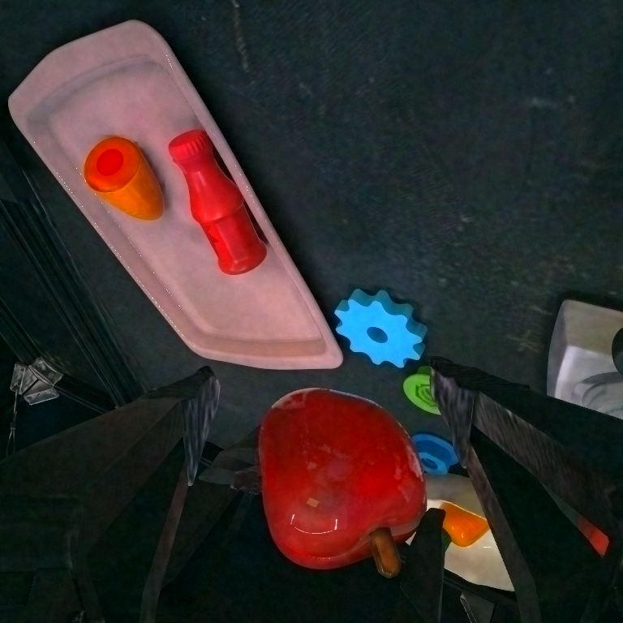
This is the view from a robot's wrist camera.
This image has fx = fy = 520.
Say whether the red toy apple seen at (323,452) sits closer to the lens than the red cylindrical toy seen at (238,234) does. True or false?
true
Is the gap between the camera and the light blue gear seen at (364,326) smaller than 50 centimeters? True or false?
true
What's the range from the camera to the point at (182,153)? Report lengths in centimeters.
24.2 centimeters
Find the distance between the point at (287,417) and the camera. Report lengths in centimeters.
16.2 centimeters
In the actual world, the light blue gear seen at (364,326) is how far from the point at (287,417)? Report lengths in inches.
5.4 inches
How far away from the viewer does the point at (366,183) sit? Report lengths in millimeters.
236 millimeters
